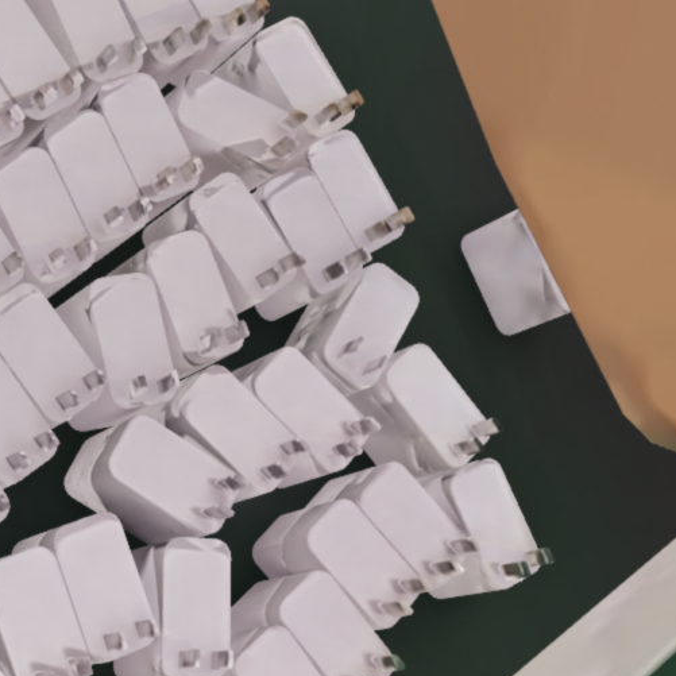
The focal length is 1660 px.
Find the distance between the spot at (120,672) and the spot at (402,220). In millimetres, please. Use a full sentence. From the spot at (120,672) to the spot at (402,220) it is 211mm.
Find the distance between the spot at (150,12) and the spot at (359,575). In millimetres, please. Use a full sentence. From the spot at (150,12) to the spot at (359,575) it is 236mm.
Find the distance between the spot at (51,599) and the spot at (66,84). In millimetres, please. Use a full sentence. From the spot at (51,599) to the spot at (66,84) it is 192mm.
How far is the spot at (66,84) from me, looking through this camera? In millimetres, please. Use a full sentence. Relative to the camera, the spot at (66,84) sits at a depth of 627mm.
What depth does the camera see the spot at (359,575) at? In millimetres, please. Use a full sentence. The spot at (359,575) lies at roughly 646mm from the camera.
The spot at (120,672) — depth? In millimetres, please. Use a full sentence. The camera is separated from the spot at (120,672) by 640mm.
